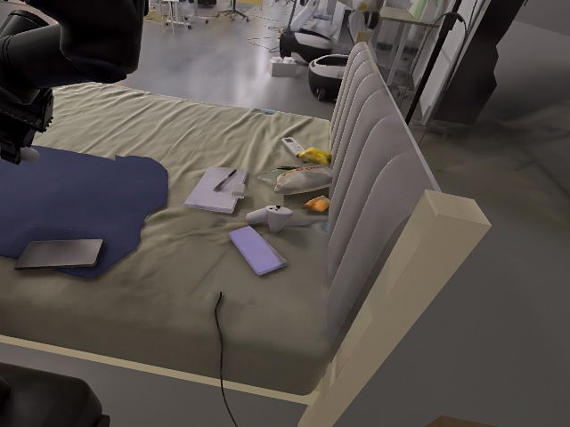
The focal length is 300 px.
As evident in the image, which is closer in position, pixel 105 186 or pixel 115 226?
pixel 115 226

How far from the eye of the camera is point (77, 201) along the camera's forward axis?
31.34 inches

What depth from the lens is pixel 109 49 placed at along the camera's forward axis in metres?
0.297

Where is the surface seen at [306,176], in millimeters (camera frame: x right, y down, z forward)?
(63, -116, 945)

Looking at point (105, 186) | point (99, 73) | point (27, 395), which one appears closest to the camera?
point (99, 73)

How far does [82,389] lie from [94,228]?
1.254 feet

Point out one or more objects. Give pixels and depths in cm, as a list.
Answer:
- white flat box [207, 200]: 86.8 cm
- yellow snack packet [315, 153]: 111.1 cm
- black phone [73, 255]: 64.5 cm
- lilac power bank [251, 239]: 77.5 cm
- white hand controller [276, 218]: 78.7 cm

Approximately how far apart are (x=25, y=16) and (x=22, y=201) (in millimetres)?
523

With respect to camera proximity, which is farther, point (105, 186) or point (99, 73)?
point (105, 186)

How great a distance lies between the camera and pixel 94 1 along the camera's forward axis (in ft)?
0.853

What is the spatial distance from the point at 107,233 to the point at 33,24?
448mm

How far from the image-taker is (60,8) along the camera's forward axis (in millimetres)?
252

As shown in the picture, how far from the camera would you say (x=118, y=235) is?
2.387 feet

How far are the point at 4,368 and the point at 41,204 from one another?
0.405 metres

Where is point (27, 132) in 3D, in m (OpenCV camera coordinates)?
(-0.525, -0.165, 0.580)

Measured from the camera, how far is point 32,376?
0.673 meters

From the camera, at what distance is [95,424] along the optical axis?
73.4cm

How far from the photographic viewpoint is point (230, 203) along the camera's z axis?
0.868m
